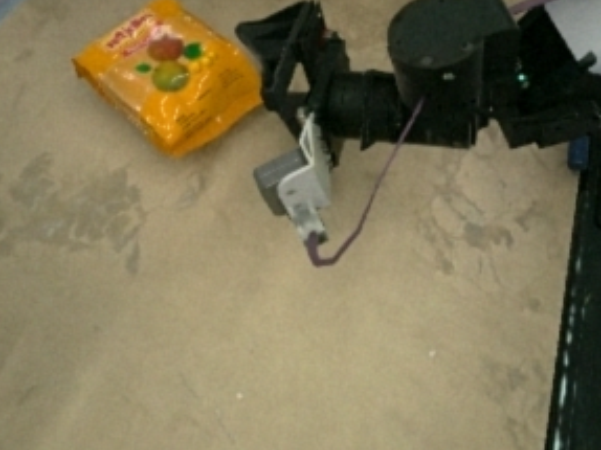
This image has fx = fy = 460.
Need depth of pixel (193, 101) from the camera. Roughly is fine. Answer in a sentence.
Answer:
As far as I can tell, pixel (193, 101) is 17 inches from the camera.
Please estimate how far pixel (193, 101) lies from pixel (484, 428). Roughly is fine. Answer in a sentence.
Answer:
The distance separating pixel (193, 101) and pixel (484, 428) is roughly 15 inches.
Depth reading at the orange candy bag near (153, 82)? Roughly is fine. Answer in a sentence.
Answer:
The orange candy bag near (153, 82) is at a depth of 17 inches.
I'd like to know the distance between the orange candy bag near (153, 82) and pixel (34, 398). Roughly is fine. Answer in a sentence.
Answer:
Measured in 3D, the distance from the orange candy bag near (153, 82) to pixel (34, 398) is 11 inches.
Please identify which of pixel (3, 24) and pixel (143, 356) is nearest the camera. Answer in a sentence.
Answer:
Between pixel (3, 24) and pixel (143, 356), the one that comes first in depth is pixel (143, 356).
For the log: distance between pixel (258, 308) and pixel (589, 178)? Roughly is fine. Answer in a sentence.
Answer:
The direct distance between pixel (258, 308) and pixel (589, 178) works out to 14 inches.
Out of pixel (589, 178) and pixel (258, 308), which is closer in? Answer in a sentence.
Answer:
In the comparison between pixel (589, 178) and pixel (258, 308), the closer to the camera is pixel (258, 308).
